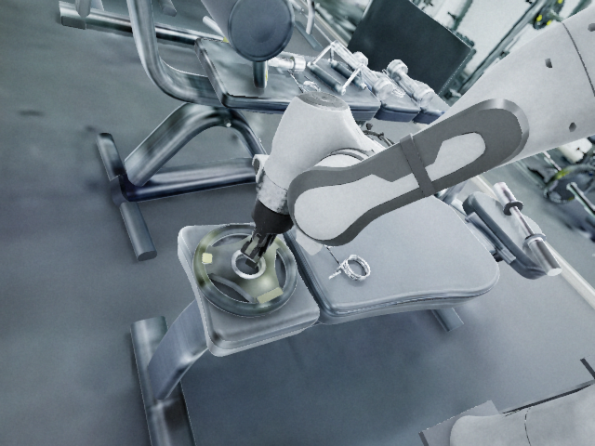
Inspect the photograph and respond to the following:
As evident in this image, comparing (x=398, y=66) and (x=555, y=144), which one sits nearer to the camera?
(x=555, y=144)

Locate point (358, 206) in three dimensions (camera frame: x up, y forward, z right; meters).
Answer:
(0.017, 0.365, 0.065)

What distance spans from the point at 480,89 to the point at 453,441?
0.572 m

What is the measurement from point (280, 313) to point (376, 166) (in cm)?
39.8

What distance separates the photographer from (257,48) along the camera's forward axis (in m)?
0.717

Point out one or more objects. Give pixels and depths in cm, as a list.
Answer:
- rowing handle [333, 81]: 122.8 cm
- gym equipment [294, 63]: 115.9 cm
- weight plate [205, 268]: 63.2 cm
- metal dumbbell [385, 85]: 130.4 cm
- silver barbell bar [501, 190]: 133.2 cm

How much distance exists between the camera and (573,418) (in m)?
0.440

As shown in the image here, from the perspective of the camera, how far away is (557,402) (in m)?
0.478

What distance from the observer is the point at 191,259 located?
0.660m

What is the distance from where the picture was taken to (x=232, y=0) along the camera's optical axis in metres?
0.640

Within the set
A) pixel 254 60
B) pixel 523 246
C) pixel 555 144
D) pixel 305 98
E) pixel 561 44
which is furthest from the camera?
pixel 523 246

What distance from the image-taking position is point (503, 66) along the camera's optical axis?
1.046 feet

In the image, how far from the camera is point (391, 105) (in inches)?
53.80

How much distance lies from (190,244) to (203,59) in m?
0.695

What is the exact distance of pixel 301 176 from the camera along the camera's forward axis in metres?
0.392

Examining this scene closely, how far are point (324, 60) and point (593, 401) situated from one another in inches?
53.43

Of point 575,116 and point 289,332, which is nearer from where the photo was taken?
point 575,116

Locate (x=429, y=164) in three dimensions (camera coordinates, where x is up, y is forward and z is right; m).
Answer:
(0.055, 0.325, 0.126)
